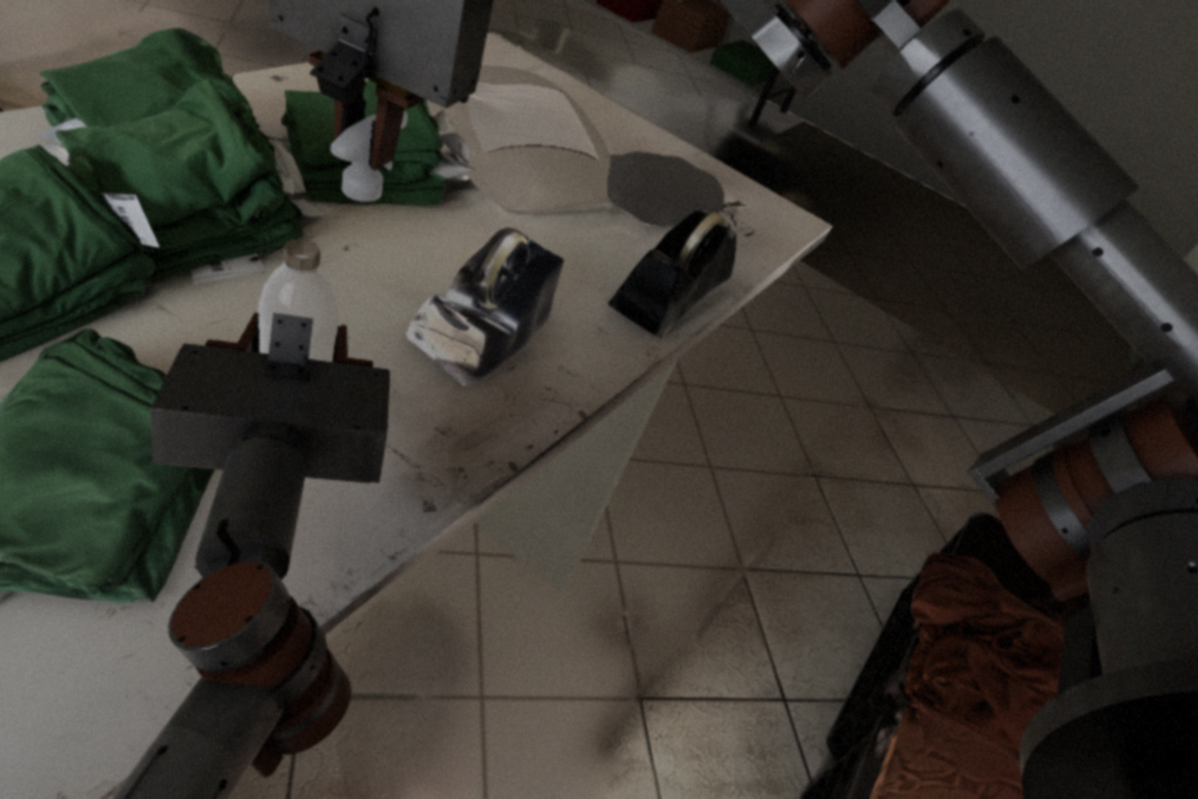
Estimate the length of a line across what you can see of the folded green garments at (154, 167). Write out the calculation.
Real size ≈ 16.7 cm
Edge pixels: (98, 187), (257, 132)
Apparent size = √((257 - 98)² + (187 - 132)²) = 168 px
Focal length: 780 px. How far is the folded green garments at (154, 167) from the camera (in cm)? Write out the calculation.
Distance = focal length × real size / apparent size = 780 × 16.7 / 168 = 77.5 cm
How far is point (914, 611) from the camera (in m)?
1.39
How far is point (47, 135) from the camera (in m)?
0.82
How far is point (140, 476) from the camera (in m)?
0.58
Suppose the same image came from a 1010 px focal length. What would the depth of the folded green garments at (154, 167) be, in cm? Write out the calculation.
Distance = focal length × real size / apparent size = 1010 × 16.7 / 168 = 100.4 cm
